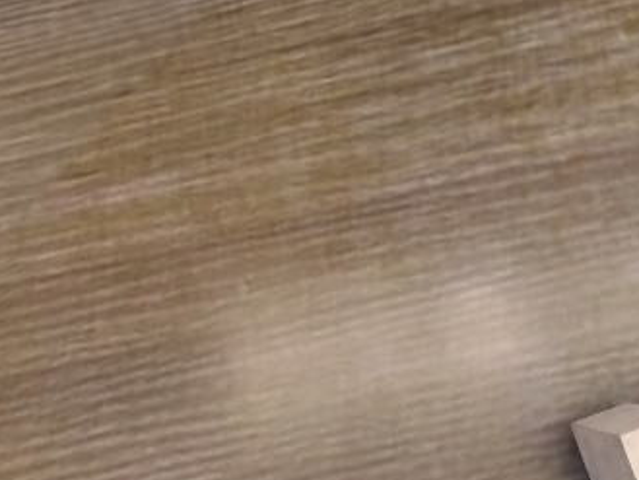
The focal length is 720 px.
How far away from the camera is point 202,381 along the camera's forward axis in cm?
18.6

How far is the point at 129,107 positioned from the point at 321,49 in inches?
2.15

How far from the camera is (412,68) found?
0.20 metres

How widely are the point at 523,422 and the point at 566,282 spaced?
39mm

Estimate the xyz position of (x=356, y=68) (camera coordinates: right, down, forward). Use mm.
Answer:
(10, -46, 199)

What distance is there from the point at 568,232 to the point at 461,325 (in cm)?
3.8

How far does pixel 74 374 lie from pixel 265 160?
75 mm

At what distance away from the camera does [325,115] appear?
7.76 inches

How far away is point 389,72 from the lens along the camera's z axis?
0.20 m

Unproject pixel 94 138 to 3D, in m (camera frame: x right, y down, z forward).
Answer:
(-0.061, -0.027, 0.195)

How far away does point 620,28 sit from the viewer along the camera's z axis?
8.00 inches

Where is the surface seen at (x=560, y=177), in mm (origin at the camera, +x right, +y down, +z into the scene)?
(65, -17, 196)

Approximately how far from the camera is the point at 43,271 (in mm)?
189

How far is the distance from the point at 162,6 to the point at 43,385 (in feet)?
0.35

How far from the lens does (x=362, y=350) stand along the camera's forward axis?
0.616ft

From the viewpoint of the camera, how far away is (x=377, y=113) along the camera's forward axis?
198 millimetres

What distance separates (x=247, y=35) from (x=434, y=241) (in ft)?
0.25

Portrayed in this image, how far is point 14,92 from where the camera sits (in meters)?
0.20
